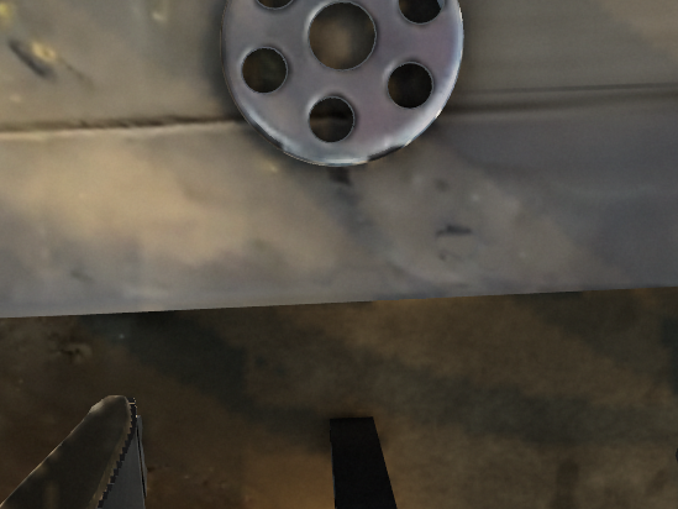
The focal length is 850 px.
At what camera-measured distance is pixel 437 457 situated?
0.994m

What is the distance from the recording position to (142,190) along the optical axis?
37.5 centimetres

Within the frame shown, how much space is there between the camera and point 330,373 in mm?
969

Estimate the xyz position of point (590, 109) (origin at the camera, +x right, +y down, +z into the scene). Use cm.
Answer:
(11.0, -6.4, 37.8)

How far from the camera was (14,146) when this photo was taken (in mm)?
371

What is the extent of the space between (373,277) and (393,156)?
0.180 ft

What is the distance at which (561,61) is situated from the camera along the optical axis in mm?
376

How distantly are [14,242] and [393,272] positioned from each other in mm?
172

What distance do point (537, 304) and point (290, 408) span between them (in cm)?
30.4

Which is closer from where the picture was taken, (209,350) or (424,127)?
(424,127)

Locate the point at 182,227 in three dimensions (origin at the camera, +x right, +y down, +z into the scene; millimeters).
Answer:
(-70, -12, 377)

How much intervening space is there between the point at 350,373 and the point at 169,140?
2.072ft

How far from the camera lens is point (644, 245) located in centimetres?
38.5

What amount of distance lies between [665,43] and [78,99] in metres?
0.258

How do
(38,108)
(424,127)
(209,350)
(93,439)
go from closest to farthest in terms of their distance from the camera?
(93,439), (424,127), (38,108), (209,350)

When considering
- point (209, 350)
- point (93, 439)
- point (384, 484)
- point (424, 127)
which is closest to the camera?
point (93, 439)

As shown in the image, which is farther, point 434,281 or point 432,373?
point 432,373

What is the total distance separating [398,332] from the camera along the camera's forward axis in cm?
96.2

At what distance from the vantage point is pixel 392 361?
0.968m

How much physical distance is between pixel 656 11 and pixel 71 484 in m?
0.371

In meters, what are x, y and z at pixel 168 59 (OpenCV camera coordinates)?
(-0.075, -0.086, 0.370)

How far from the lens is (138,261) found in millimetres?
377

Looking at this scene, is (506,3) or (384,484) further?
(384,484)
